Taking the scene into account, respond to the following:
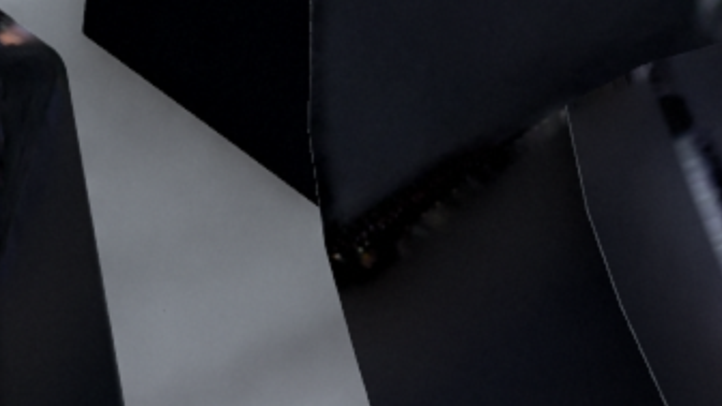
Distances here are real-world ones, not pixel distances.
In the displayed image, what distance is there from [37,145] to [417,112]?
13.0 centimetres

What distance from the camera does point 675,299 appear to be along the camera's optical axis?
5.605 feet

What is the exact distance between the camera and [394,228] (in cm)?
173.5

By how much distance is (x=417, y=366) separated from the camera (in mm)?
1747

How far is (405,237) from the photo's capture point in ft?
5.701

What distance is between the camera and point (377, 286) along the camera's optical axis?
1.734m

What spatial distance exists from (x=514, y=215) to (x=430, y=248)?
35mm

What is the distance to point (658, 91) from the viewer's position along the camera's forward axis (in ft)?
5.589

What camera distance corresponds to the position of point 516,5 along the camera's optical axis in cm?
174.4

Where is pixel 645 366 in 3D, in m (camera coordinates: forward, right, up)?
(1.794, 0.100, -0.058)

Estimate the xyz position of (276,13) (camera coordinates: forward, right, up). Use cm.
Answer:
(193.3, -3.2, 7.2)

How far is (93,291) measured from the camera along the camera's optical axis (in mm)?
1760

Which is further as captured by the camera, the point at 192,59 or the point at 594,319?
the point at 192,59

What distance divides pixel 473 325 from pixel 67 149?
0.154 metres

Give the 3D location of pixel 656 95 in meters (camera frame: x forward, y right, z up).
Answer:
(1.704, 0.099, 0.036)

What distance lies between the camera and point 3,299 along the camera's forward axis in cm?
173.3

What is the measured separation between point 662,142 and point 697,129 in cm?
1.3

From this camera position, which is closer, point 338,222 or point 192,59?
point 338,222

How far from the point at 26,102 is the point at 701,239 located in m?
0.230

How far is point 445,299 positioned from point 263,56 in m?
0.227

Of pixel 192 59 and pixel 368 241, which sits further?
pixel 192 59
